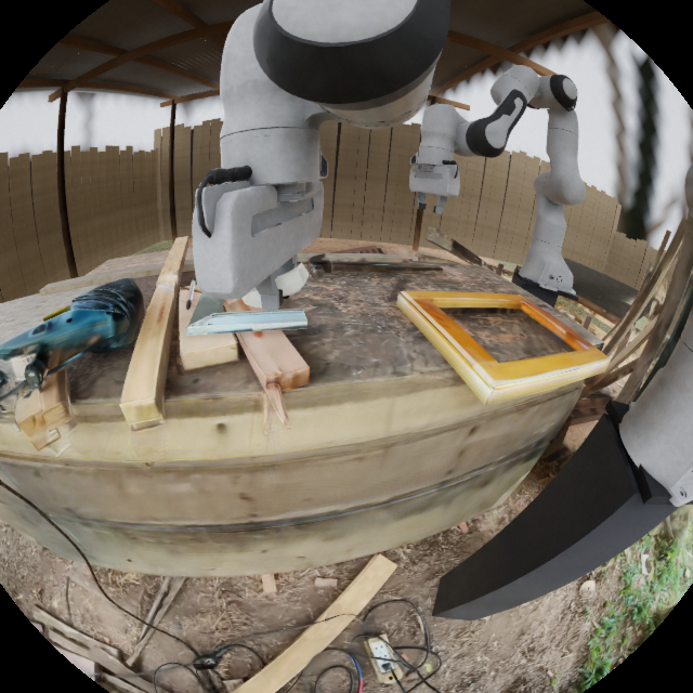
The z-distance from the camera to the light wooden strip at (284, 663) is 17 in.
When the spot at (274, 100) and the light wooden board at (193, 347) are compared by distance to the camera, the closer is the spot at (274, 100).
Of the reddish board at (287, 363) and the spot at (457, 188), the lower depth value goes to the reddish board at (287, 363).
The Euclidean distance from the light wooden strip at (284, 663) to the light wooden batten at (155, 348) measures 34 in.
